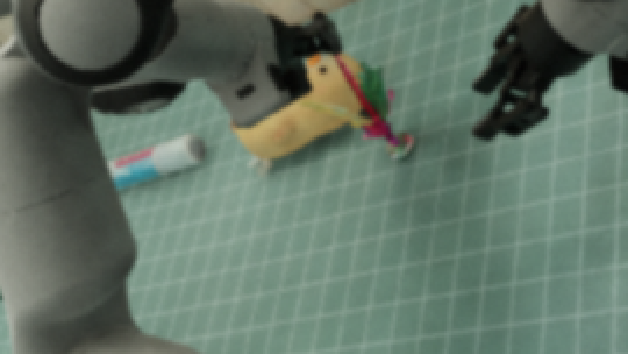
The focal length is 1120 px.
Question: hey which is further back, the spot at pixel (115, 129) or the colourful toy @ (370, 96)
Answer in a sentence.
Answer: The more distant is the spot at pixel (115, 129).

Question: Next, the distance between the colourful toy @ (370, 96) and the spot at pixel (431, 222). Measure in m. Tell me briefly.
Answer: Looks like 0.18 m.

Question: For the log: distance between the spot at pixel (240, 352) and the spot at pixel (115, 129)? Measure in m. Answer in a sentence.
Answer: It comes to 0.64 m.

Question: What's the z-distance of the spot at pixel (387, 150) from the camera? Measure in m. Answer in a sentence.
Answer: It's 1.41 m away.

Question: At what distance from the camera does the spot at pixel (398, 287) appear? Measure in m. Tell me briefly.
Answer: Depth: 1.30 m.

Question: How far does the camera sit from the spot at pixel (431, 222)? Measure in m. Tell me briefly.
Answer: 1.32 m, roughly.

